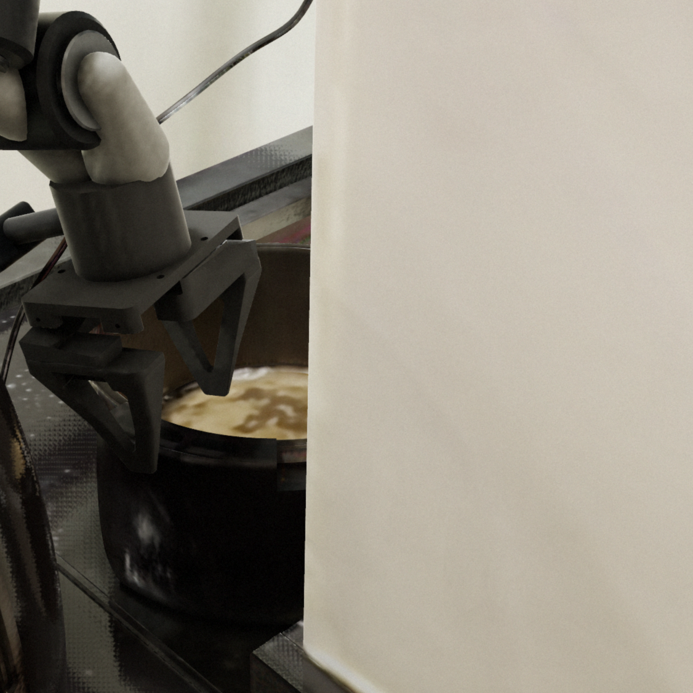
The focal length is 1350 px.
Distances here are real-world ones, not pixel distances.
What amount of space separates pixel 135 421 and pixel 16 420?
16.2cm

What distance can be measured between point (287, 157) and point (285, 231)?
66 mm

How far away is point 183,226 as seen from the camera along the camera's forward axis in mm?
635

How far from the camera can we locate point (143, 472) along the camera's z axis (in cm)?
66.3

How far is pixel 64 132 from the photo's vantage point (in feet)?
1.83

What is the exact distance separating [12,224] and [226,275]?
0.11m

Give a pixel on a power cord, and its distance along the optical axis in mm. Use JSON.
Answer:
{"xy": [231, 65], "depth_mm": 662}

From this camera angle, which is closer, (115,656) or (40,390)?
(115,656)

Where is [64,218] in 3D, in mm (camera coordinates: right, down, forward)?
(-129, -59, 617)

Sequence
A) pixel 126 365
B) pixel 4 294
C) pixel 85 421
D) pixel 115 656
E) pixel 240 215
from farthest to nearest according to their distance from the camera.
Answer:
1. pixel 240 215
2. pixel 4 294
3. pixel 85 421
4. pixel 115 656
5. pixel 126 365

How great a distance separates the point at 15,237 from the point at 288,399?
271 mm

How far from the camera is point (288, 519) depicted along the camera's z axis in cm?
68.4

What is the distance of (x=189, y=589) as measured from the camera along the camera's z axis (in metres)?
0.72

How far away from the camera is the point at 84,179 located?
0.61 meters

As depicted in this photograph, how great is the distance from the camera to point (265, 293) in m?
0.89

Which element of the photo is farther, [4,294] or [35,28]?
[4,294]

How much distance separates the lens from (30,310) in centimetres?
62.1

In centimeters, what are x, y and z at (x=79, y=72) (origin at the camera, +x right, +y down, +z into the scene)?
(-11.0, -11.3, 55.5)
